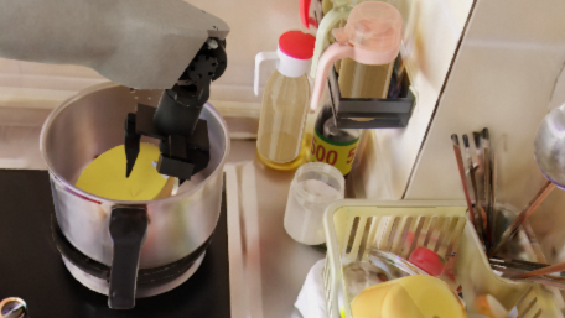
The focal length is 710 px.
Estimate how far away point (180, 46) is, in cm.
81.3
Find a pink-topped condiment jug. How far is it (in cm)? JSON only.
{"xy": [361, 68], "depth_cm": 93.2}
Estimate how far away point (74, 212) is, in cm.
93.7
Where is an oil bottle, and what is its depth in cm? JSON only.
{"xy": [286, 134], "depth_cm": 124.3}
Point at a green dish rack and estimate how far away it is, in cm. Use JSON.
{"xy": [486, 296], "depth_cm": 96.4}
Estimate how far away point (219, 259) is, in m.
1.123
